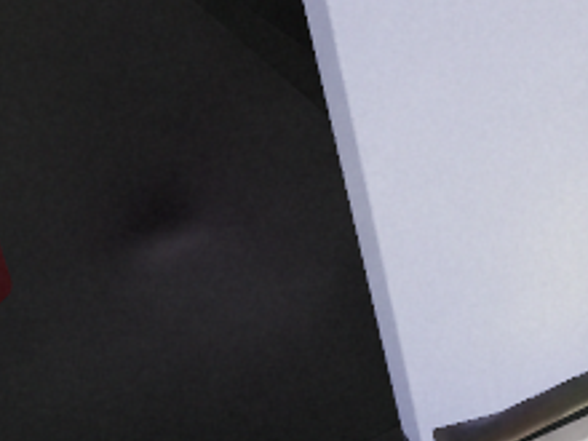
Please report the distance between the lens and the spot at pixel 386,70. 0.236 m.
Please report the distance between the lens and the spot at pixel 461,89. 0.247 m.
Please report the distance between the lens and the spot at pixel 458,41. 0.240 m.
Please report the distance between the lens and the spot at pixel 402,343. 0.283 m.
Please report the distance between the lens and the spot at pixel 354,78. 0.234 m.
Please report the distance between the lens and the spot at pixel 418,420. 0.303 m.
The spot at pixel 530,351 is how far from the spot at pixel 402,343? 0.063 m.
what is distance of the spot at pixel 530,351 to the camera 0.307 m.
